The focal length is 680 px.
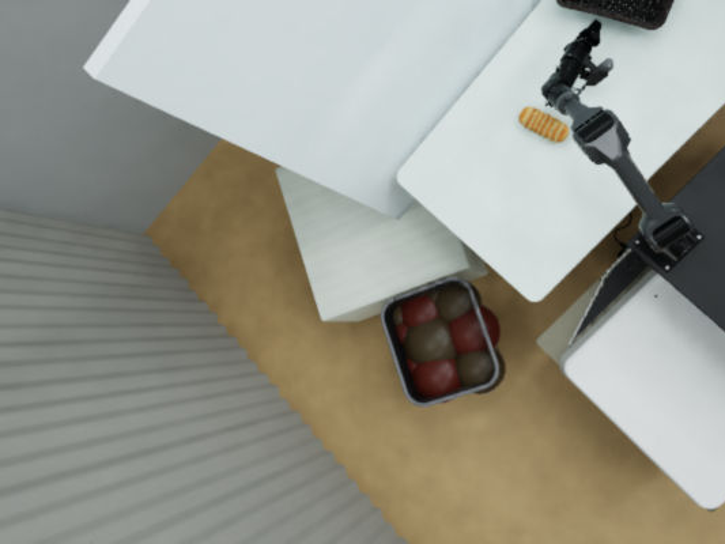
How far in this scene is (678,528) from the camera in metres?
2.432

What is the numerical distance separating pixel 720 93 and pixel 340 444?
192.9 centimetres

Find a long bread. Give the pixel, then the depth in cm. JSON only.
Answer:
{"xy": [540, 125], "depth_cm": 191.7}

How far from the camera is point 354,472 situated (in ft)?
9.405

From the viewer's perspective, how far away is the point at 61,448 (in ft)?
5.867

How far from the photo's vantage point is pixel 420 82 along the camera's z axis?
182.0cm

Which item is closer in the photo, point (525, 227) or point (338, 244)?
point (525, 227)

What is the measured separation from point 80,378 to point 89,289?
1.757ft

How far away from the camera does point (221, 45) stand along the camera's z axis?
117.1 centimetres

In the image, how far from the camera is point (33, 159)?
2.494m

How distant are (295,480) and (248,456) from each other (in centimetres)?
22.2

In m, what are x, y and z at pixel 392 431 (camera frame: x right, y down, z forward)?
(0.124, 0.662, 2.821)

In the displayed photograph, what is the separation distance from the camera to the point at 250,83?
1303 mm

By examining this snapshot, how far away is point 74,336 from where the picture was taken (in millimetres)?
2216

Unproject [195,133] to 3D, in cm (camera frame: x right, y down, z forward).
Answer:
(-74.8, -61.7, 304.2)

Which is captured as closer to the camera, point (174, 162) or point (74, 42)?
point (74, 42)

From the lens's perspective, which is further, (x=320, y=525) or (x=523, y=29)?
(x=320, y=525)

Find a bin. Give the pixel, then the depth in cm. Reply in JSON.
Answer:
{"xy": [453, 344], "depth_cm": 240.4}

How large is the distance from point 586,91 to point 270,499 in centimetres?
162.2
